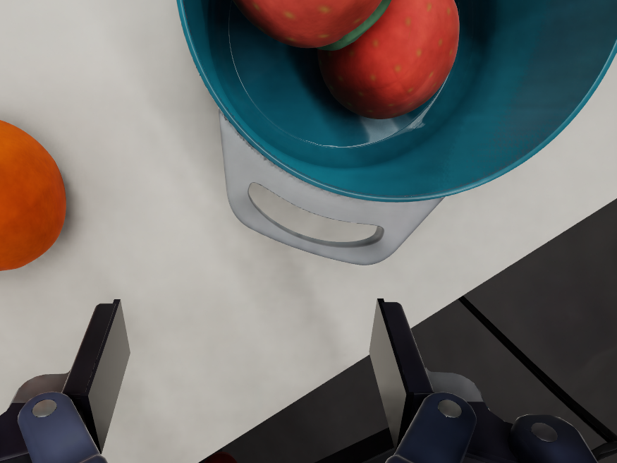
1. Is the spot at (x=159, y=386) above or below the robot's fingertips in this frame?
Below
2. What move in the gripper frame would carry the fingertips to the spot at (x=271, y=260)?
Right by 0.9 cm, down by 1.7 cm, forward by 5.5 cm
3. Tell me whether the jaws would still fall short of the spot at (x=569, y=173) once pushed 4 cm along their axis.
Yes
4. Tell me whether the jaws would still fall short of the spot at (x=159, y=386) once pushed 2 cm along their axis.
Yes
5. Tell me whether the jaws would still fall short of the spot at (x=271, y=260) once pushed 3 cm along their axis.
Yes
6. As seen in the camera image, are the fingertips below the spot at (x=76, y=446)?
No
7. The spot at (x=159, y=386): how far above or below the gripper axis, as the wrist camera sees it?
Down by 7.0 cm
